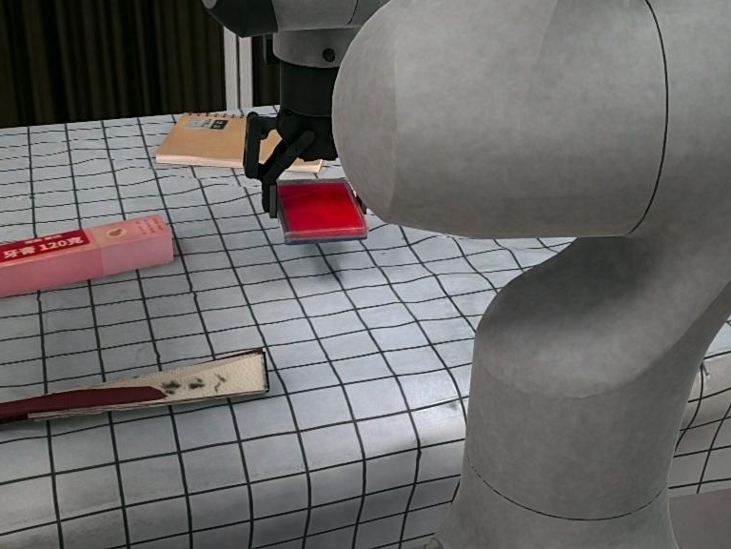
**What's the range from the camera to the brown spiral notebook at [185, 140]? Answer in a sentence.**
The z-distance from the camera to the brown spiral notebook at [185, 140] is 1300 mm.

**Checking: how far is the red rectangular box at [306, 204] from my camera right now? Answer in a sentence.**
From the viewpoint of this photo, the red rectangular box at [306, 204] is 1016 mm away.

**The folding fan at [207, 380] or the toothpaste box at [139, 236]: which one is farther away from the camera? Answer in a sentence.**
Of the pair the folding fan at [207, 380] and the toothpaste box at [139, 236], the one farther out is the toothpaste box.

